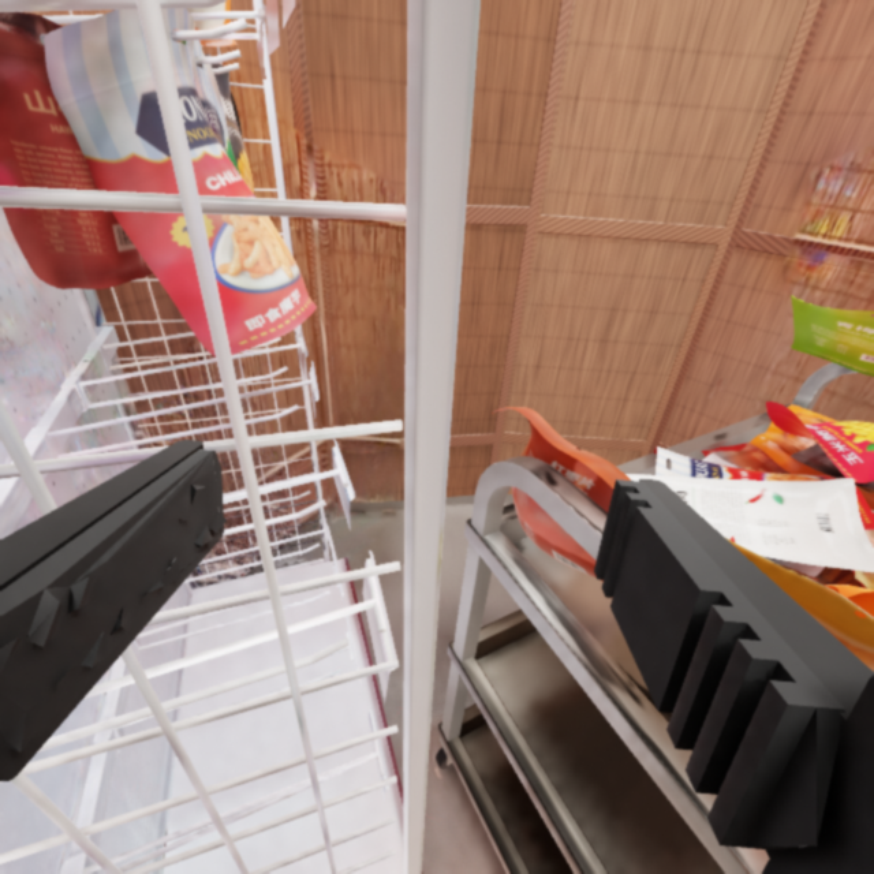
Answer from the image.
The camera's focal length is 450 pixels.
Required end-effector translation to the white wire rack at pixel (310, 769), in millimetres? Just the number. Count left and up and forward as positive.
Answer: [+66, -208, +96]
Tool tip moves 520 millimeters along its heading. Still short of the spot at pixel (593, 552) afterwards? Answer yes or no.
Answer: no
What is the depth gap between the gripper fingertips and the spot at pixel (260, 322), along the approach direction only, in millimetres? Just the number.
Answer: 350
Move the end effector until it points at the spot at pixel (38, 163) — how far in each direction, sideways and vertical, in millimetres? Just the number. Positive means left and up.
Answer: [+293, +104]
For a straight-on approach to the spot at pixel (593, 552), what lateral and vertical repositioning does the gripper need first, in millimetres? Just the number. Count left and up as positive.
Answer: [-121, -183]
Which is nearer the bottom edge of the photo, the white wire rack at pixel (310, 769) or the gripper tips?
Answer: the white wire rack at pixel (310, 769)
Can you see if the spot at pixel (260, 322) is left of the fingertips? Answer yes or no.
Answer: yes
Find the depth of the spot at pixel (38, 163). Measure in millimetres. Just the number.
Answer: 325
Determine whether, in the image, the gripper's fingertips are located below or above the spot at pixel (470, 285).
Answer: below
